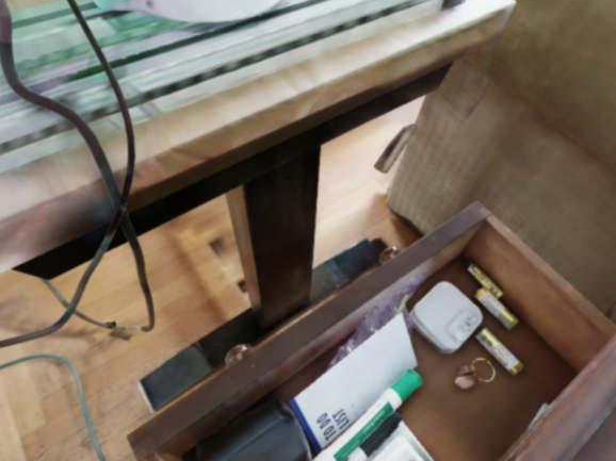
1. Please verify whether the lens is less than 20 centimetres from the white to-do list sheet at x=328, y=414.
no
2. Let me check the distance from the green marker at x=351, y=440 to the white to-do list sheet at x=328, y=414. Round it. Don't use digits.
three centimetres
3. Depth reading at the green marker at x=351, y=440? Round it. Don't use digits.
thirty-two centimetres
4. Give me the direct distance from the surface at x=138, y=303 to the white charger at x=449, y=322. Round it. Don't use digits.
eighty-two centimetres
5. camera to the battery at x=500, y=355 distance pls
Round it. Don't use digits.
thirty-seven centimetres
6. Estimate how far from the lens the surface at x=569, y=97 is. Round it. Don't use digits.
fifty-two centimetres
